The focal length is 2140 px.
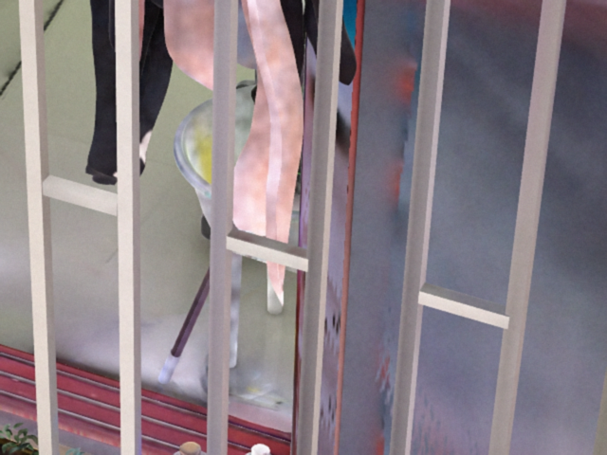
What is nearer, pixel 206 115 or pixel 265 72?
pixel 265 72

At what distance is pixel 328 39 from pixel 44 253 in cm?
56.2

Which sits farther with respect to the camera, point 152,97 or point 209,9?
point 152,97

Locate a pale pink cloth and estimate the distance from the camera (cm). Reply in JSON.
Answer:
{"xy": [266, 188], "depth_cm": 300.3}

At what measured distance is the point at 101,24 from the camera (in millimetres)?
3186

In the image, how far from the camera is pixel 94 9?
3180 millimetres

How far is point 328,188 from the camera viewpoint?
2548 mm

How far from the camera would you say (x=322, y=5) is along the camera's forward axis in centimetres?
240.3

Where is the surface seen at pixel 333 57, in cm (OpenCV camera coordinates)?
(3.4, -19.4, 243.5)

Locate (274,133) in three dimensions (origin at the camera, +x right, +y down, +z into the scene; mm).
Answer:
(-40, -129, 2931)

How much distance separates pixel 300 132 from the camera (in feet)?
9.698

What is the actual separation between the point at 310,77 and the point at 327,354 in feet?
1.909

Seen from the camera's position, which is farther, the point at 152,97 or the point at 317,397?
the point at 152,97

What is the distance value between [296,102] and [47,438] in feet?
1.896

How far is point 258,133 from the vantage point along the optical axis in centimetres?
305.8

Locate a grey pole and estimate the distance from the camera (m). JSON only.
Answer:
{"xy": [174, 354], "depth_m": 4.305}

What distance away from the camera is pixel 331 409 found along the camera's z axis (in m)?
3.958

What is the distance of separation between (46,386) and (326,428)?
45.87 inches

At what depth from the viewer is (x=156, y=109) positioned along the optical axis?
3261mm

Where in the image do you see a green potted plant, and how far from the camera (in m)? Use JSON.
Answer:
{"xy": [22, 444], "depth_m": 3.727}
